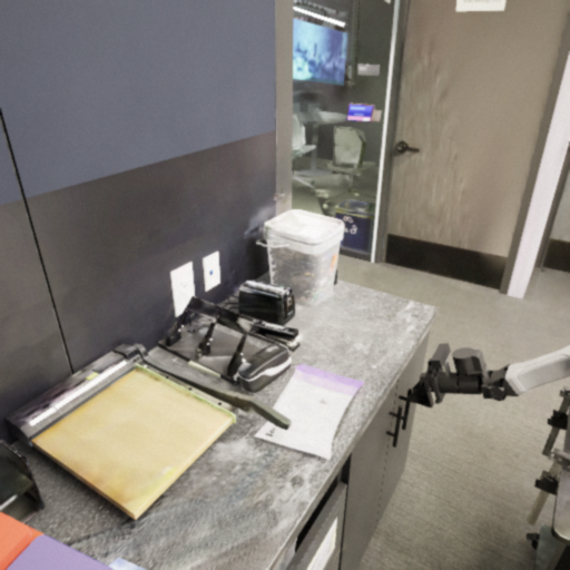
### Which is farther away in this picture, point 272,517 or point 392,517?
Point 392,517.

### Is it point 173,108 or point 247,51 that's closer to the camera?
Point 173,108.

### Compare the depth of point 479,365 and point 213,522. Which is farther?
Point 479,365.

